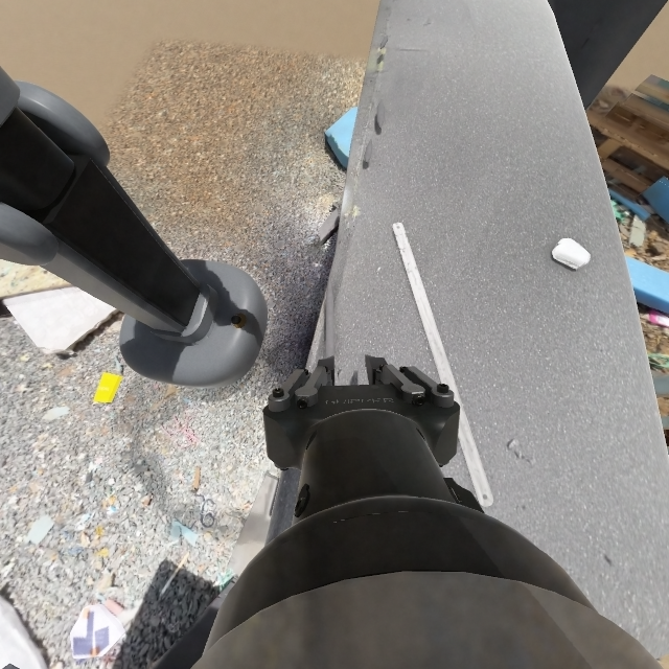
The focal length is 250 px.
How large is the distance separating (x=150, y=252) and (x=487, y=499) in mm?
853

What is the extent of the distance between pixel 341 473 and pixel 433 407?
68 millimetres

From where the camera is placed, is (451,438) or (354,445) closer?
(354,445)

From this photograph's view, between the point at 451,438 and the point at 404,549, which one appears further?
the point at 451,438

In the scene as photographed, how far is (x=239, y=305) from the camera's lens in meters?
1.043

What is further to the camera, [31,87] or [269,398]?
[31,87]

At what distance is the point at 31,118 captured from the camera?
41.4 cm

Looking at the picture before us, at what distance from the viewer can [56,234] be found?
0.445 m

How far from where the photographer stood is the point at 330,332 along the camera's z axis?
0.866 ft

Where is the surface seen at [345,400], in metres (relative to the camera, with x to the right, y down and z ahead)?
(0.005, 0.033, 0.125)

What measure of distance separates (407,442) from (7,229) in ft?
1.999

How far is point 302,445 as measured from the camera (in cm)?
10.1

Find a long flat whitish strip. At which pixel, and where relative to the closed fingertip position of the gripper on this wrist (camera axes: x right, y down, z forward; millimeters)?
(480, 482), offset (115, 110, -12)

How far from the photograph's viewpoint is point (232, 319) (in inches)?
39.66

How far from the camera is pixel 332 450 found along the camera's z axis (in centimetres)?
7.5

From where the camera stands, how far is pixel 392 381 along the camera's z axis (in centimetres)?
14.3

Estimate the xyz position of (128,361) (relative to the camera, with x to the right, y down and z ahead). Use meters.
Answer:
(-0.817, 0.105, 1.000)

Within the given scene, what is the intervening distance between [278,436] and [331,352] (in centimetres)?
15.0
